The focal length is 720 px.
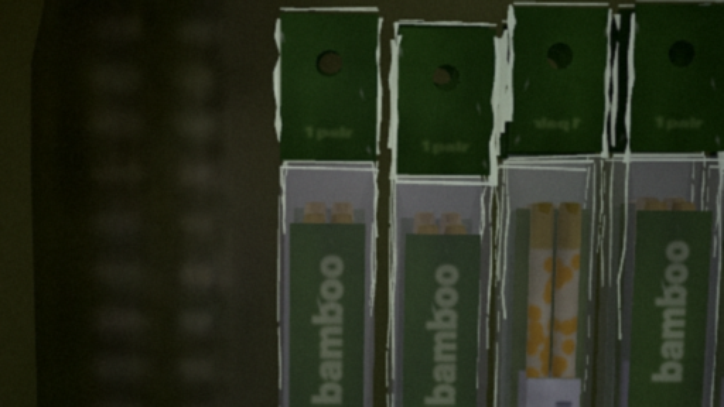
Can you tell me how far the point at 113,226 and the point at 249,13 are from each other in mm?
70

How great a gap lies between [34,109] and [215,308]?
0.241 ft

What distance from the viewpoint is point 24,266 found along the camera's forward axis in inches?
7.77

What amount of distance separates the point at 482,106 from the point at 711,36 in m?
0.059

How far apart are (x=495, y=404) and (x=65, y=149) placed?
0.137 metres

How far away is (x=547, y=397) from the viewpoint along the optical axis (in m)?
0.185

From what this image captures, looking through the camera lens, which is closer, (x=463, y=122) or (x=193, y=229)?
(x=463, y=122)

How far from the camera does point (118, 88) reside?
19.8 centimetres

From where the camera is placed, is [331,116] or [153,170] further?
[153,170]

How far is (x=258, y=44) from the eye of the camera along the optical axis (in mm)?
197

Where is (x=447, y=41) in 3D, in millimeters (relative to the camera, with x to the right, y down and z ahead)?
(21, -40, 178)

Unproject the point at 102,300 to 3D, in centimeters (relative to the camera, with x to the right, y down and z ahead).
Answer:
(-7.3, 2.7, 20.3)

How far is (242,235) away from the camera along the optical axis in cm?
20.2

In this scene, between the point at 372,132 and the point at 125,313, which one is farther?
the point at 125,313

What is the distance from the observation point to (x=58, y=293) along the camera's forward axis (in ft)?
0.664

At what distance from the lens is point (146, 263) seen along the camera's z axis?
0.664ft

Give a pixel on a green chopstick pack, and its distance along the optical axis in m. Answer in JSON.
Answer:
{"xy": [337, 304], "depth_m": 0.183}

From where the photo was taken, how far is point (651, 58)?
179 mm
